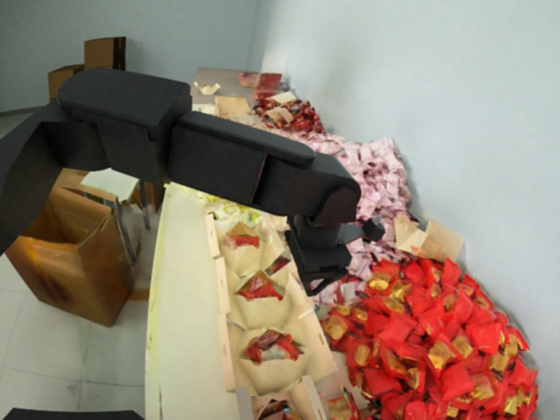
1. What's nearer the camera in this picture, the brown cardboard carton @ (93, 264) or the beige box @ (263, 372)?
the beige box
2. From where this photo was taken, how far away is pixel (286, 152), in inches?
10.7 inches
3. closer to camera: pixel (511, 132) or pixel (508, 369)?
pixel (508, 369)
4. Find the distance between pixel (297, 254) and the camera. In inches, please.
14.6 inches
